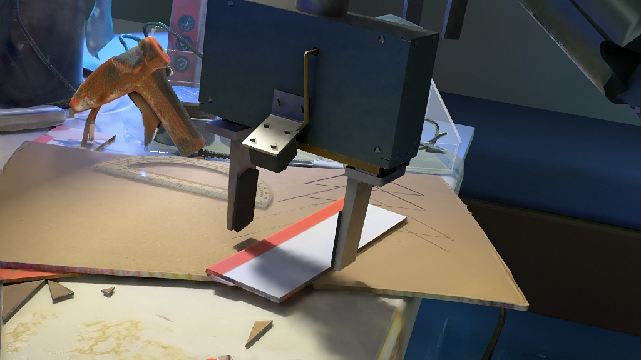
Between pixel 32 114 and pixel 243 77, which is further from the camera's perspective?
pixel 32 114

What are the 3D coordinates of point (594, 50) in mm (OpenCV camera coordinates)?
(124, -58, 402)

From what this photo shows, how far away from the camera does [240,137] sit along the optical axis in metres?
0.616

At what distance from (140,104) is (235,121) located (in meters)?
0.253

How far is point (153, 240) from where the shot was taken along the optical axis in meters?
0.632

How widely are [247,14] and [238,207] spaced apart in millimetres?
140

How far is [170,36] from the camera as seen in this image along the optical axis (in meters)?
1.024

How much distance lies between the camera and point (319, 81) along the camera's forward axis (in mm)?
563

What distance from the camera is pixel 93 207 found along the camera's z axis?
67.3cm

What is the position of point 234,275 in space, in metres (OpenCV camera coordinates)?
(-0.057, 0.064, 0.591)

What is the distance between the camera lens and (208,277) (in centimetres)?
58.9

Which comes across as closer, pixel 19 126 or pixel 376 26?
pixel 376 26

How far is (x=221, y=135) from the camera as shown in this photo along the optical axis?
61.6 cm

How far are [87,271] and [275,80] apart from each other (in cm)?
17.5

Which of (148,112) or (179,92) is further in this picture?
(179,92)

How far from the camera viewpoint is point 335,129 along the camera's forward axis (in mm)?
565

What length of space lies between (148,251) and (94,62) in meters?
0.795
